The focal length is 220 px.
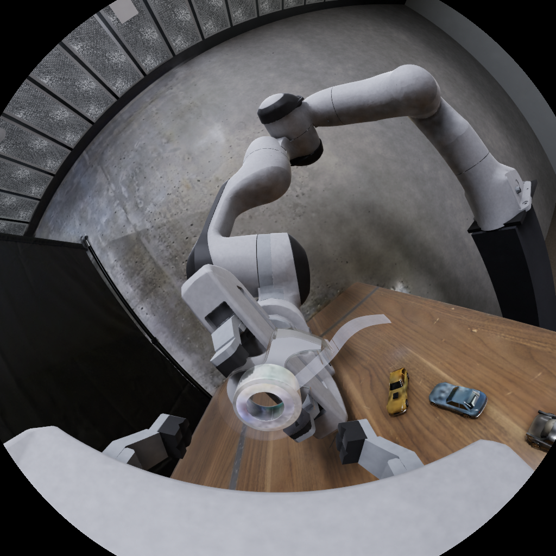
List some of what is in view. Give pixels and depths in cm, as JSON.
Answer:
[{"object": "blue toy car", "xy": [448, 397], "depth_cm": 15.7}, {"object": "yellow toy car", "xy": [400, 380], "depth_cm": 23.4}]

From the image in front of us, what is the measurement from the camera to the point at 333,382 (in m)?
0.23

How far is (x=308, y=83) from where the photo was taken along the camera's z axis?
79.2cm

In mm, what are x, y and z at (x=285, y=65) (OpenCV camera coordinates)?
(39, -1117, 786)

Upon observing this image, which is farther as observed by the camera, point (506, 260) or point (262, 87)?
point (262, 87)

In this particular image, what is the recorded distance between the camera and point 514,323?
152 mm

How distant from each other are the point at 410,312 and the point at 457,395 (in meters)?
0.25

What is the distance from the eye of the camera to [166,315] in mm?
862

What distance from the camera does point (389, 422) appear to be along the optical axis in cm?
20.6

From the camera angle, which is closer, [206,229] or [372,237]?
[206,229]

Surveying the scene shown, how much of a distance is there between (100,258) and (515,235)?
1.50 metres

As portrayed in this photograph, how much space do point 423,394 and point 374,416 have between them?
0.231 feet

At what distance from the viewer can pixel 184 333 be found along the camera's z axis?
862mm

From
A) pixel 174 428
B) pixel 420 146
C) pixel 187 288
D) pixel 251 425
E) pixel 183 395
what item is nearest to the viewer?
pixel 174 428

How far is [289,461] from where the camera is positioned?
249 millimetres

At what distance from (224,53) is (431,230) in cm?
148.1

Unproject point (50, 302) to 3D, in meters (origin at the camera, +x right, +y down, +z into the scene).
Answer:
(-0.685, 0.075, 0.412)

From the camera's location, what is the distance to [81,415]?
30.2 cm
